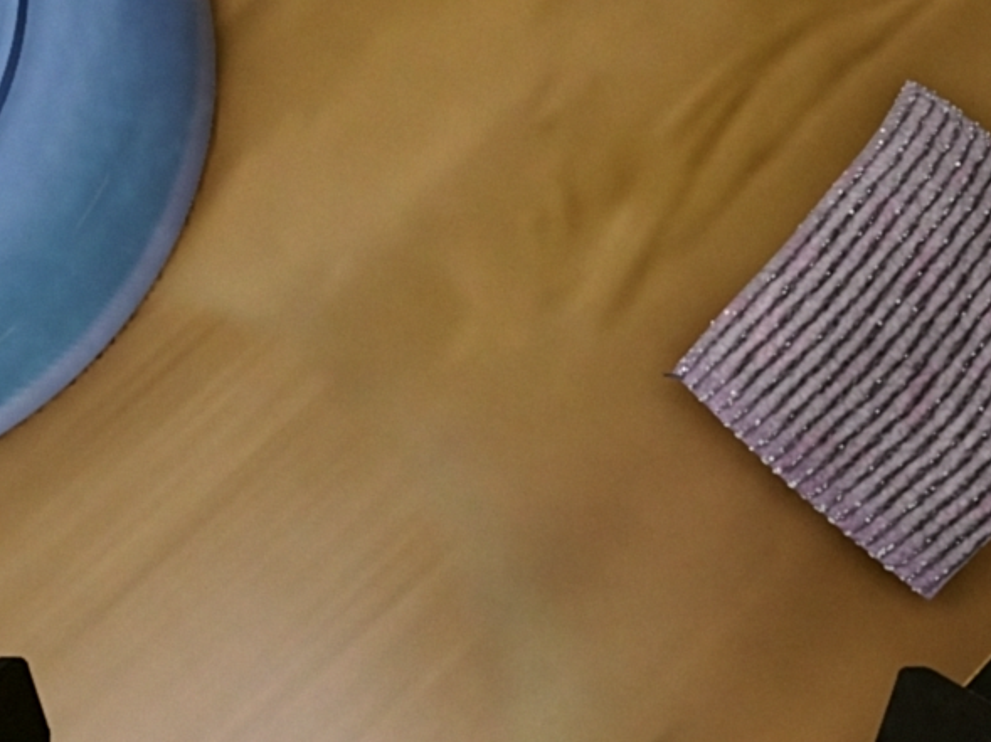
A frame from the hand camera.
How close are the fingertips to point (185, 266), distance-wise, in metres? 0.203 metres
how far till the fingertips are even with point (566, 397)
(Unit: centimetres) 15.9 centimetres
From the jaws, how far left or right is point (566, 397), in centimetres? 2.7 centimetres right
